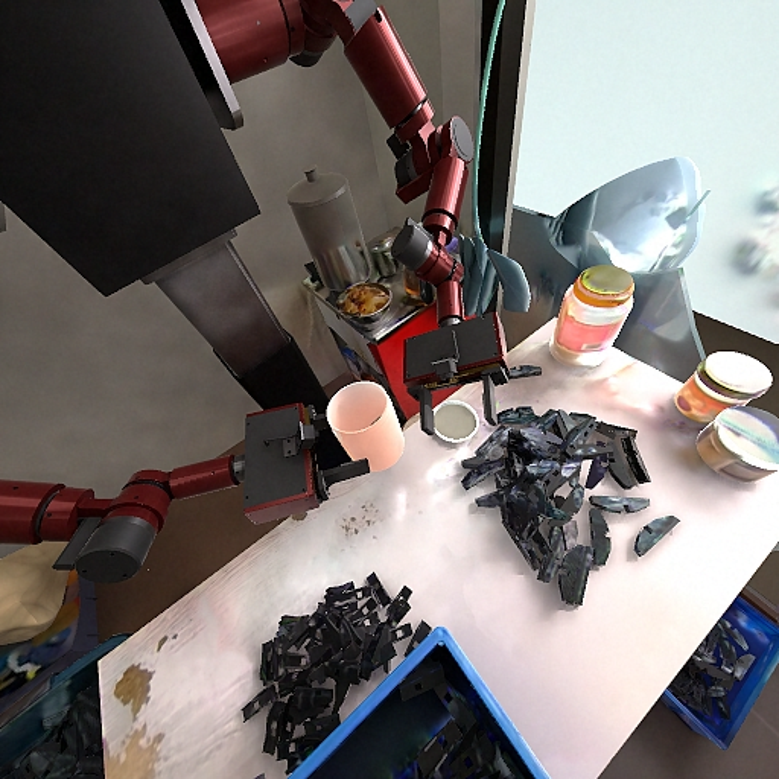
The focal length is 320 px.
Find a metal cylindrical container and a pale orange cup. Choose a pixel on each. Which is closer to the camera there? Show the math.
Metal cylindrical container: pixel (346, 256), depth ≈ 84.7 cm
Pale orange cup: pixel (353, 420), depth ≈ 48.5 cm
Compare the depths: 48.5 < 84.7
Closer to the camera: pale orange cup
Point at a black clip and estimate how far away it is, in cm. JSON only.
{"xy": [347, 674], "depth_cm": 38.5}
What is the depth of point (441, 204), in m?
0.54
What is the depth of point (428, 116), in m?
0.58
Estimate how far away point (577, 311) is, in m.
0.54
